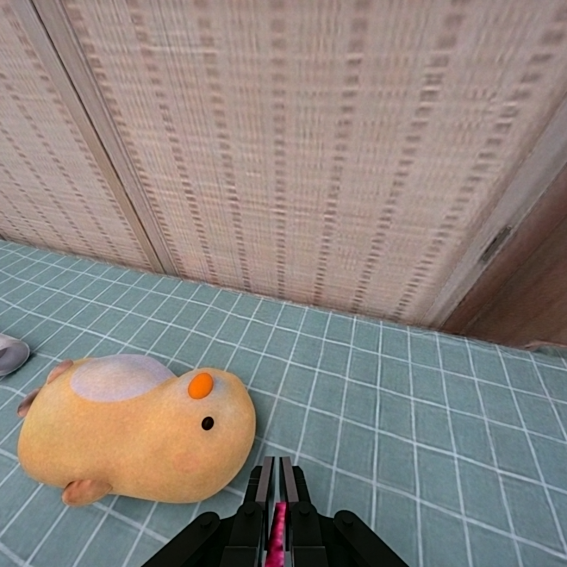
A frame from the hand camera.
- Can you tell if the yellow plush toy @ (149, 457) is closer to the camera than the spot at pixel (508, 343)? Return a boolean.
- True
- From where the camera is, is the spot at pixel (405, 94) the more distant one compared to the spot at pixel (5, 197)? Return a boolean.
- False
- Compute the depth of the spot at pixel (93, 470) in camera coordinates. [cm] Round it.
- 18 centimeters
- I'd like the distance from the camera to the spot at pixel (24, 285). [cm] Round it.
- 41 centimeters
